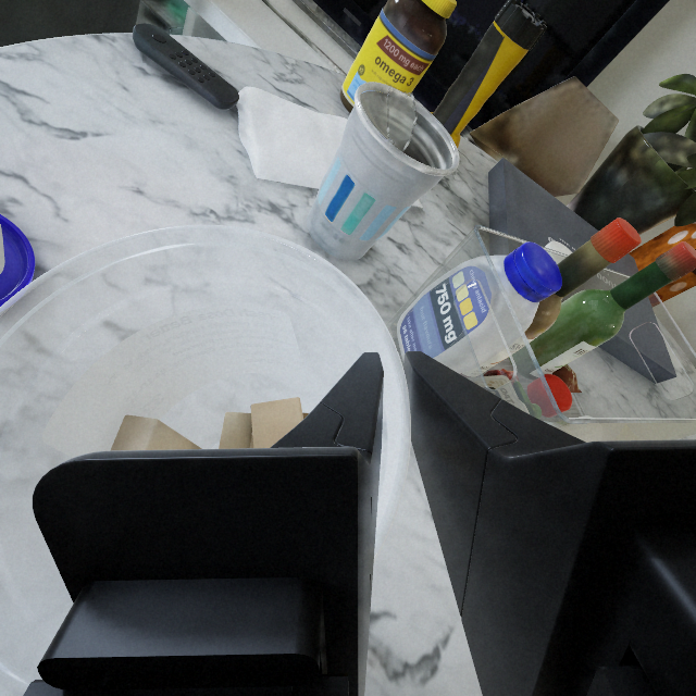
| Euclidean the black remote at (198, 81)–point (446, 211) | 12.7 in. |
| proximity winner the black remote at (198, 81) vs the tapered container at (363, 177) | The tapered container. |
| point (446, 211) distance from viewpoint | 22.6 in. |
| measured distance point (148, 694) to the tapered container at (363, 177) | 13.6 in. |
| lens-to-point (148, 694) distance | 1.5 in. |
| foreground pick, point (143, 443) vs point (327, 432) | Point (327, 432). |
